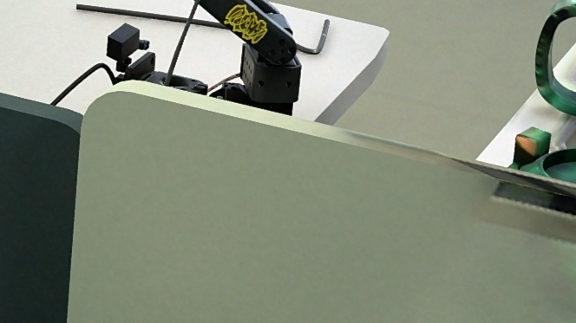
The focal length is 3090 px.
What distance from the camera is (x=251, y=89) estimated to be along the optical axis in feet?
7.398

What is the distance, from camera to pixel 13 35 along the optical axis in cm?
256.7

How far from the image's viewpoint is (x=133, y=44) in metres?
2.290

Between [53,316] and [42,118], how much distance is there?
132 millimetres

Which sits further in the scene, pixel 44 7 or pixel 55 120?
pixel 44 7

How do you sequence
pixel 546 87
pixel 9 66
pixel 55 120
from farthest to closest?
pixel 9 66 > pixel 546 87 > pixel 55 120

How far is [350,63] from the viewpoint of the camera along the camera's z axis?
2.581 metres

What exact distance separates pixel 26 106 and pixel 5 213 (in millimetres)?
71

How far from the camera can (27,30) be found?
8.465ft

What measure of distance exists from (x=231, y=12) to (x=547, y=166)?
0.308 meters

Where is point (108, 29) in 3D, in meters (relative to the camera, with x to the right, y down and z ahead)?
(-0.151, -0.112, 2.601)

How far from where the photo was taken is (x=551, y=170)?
6.596 ft

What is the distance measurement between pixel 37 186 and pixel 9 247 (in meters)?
0.048

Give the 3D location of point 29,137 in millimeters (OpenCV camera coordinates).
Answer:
(-157, -15, 1880)

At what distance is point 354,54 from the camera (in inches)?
102.33

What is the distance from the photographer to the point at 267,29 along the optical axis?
2219 mm

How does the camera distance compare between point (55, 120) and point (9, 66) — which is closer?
point (55, 120)

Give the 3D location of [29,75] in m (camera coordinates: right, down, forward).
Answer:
(-0.209, -0.069, 2.493)

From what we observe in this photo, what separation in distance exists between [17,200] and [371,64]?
2.430ft

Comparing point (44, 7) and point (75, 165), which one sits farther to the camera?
point (44, 7)

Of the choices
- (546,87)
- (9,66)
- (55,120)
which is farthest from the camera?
(9,66)

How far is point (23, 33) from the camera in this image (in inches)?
101.35

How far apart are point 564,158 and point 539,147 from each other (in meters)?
0.025
